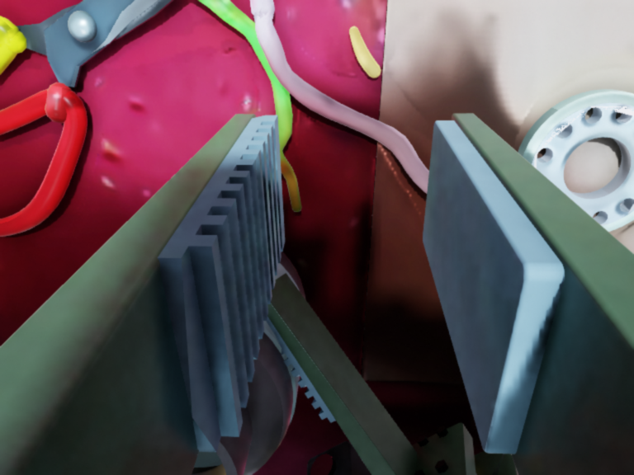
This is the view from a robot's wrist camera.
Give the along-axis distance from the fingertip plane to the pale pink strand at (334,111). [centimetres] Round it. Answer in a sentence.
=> The forward distance from the fingertips along the gripper's pointing direction to the pale pink strand at (334,111) is 9 centimetres.
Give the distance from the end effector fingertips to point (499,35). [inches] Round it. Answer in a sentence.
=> Point (499,35) lies roughly 4 inches from the fingertips.
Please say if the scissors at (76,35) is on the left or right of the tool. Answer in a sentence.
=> Relative to the end effector, the scissors at (76,35) falls on the left.
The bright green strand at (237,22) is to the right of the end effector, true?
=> No
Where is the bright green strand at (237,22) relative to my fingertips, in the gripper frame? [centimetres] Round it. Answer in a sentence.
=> In the end effector's own frame, reaching the bright green strand at (237,22) takes a move of 4 centimetres to the left, 2 centimetres up and 9 centimetres forward.
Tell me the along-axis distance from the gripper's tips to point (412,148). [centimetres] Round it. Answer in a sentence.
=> Counting only the direction the gripper points, point (412,148) is ahead of the jaw tips by 9 centimetres.
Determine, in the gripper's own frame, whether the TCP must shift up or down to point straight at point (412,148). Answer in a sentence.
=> In the gripper's own frame, pointing straight at point (412,148) requires the gripper to move down.
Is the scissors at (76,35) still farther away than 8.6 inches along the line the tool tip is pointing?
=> No
